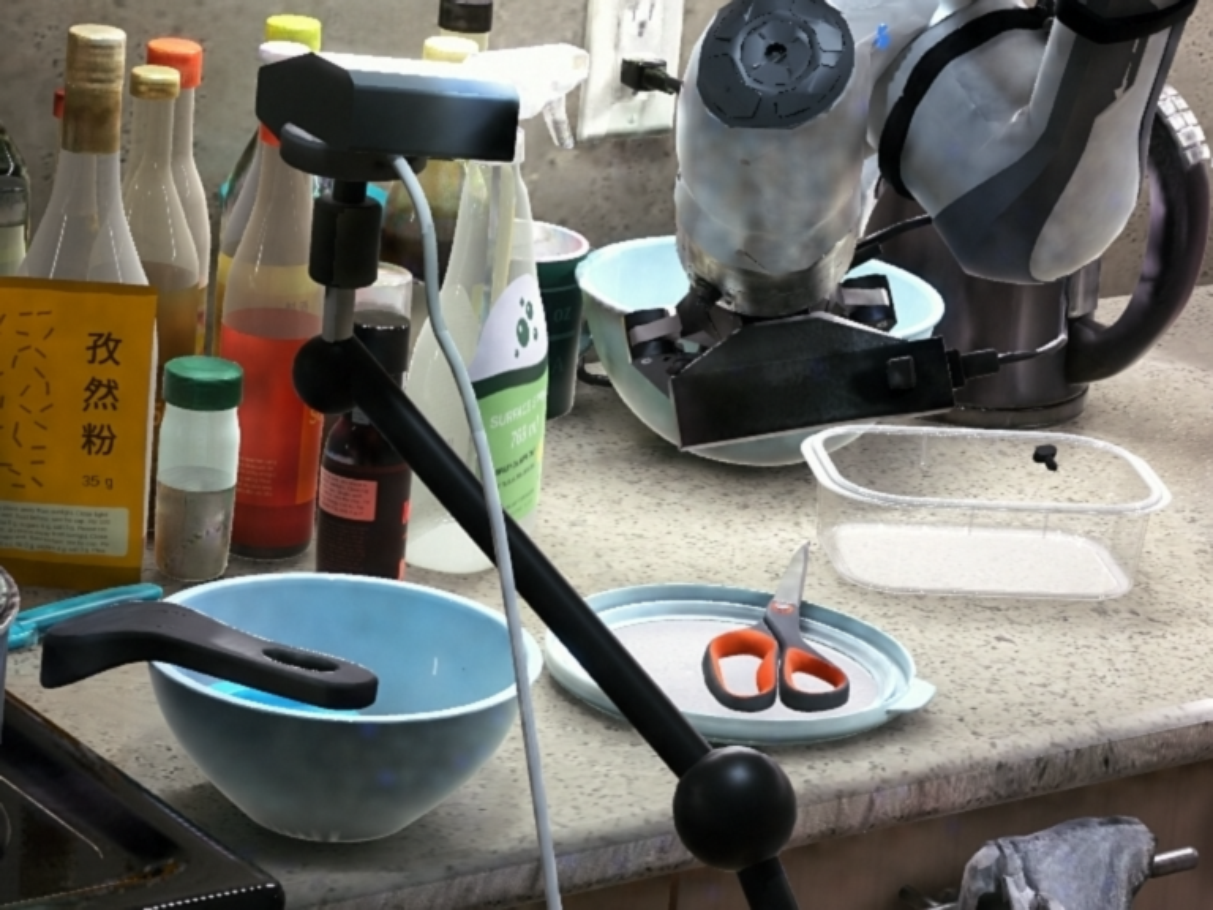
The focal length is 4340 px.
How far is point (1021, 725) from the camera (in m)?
2.19
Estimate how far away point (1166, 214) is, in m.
2.60
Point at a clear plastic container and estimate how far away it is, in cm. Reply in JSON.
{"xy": [961, 518], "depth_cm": 233.8}
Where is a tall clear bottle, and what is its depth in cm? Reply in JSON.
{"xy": [71, 229], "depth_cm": 221.4}
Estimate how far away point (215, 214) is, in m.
2.52
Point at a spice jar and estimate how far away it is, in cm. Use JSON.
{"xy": [182, 542], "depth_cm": 226.5}
